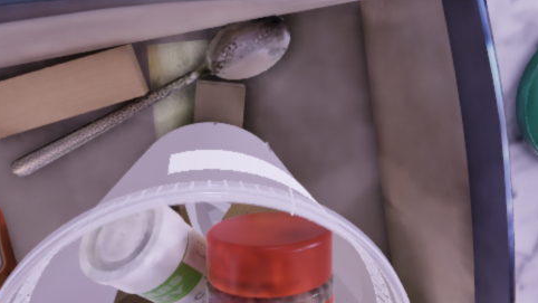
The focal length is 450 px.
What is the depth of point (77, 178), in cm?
24.4
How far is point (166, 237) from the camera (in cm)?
14.0
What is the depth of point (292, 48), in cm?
24.5
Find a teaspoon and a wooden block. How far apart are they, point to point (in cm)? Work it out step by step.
Teaspoon: at (236, 54), depth ≈ 23.9 cm
Wooden block: at (112, 67), depth ≈ 21.8 cm
Difference across the image ≈ 5.9 cm
Depth difference = 23.9 - 21.8 = 2.1 cm
Straight-line distance = √(difference across the image² + depth difference²) = √(5.9² + 2.1²) = 6.3 cm
